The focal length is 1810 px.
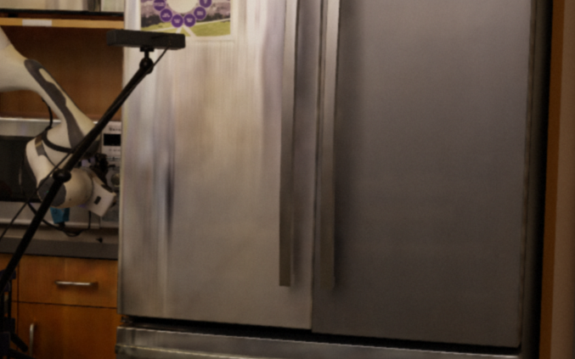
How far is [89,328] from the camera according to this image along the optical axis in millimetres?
4316

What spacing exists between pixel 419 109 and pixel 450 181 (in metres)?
0.17

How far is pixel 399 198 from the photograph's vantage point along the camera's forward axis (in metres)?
3.90

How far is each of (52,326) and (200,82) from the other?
762 millimetres

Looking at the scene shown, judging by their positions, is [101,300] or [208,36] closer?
[208,36]

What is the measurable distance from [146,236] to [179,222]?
0.08 m

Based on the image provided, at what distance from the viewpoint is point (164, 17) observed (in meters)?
3.99

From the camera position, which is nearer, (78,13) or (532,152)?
(532,152)

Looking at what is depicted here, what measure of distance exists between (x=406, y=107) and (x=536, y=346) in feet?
2.48

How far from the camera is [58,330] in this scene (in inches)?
170.69

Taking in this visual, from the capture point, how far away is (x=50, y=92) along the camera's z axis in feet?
13.39

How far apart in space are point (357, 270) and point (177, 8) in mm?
695

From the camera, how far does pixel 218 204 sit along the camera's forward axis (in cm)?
399.9

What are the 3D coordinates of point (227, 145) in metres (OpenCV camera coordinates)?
(-0.132, -0.075, 3.984)

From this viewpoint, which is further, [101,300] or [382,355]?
[101,300]

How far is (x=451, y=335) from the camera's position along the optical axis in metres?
3.90

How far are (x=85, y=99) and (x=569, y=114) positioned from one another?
4.506 feet

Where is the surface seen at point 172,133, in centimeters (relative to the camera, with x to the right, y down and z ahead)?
(-25.4, -10.1, 401.2)

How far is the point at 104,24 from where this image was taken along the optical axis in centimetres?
434.9

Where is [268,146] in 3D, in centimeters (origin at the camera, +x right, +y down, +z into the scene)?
(-4.1, -7.2, 396.1)

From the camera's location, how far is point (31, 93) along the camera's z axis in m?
4.92
